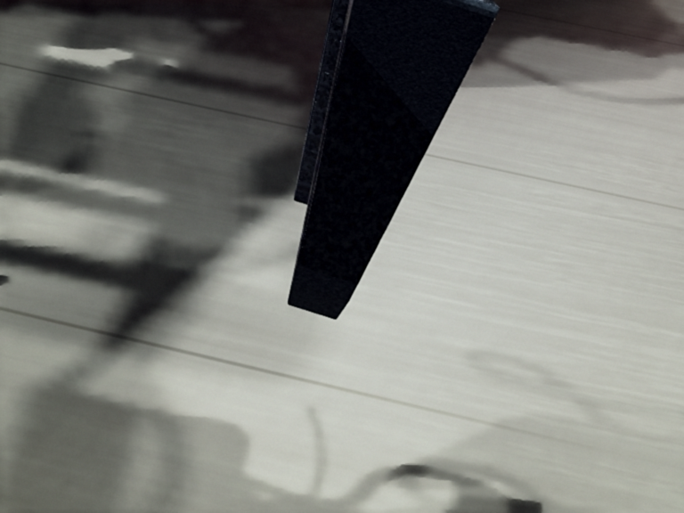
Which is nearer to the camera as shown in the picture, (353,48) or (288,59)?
(353,48)

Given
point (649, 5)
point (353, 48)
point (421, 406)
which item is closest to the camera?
point (353, 48)

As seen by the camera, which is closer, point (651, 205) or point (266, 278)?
point (266, 278)

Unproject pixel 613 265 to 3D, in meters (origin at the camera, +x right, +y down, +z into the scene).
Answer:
(0.089, 0.003, 0.742)

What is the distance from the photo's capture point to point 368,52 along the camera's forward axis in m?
0.429

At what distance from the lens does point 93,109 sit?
0.815 meters

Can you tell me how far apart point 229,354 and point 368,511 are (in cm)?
9.0

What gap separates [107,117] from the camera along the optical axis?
0.810 meters

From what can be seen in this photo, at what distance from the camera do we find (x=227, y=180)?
76.9cm

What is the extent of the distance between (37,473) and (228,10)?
0.407 meters

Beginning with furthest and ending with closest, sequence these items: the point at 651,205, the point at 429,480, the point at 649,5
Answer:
1. the point at 649,5
2. the point at 651,205
3. the point at 429,480

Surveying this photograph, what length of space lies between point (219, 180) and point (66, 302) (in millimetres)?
118

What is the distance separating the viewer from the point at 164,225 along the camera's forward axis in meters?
0.726

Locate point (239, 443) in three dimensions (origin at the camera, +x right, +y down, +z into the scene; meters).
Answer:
(-0.027, 0.049, 0.598)

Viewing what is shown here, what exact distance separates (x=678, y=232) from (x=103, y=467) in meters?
0.273

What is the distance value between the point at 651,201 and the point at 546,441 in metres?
0.200

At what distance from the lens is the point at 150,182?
758 mm

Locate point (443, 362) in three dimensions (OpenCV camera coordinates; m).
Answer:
(0.029, 0.031, 0.659)

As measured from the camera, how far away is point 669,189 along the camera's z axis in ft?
2.673

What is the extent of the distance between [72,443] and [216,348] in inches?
2.92

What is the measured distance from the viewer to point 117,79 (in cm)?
84.8

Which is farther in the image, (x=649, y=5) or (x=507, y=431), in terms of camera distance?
(x=649, y=5)

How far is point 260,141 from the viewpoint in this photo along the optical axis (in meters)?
0.807
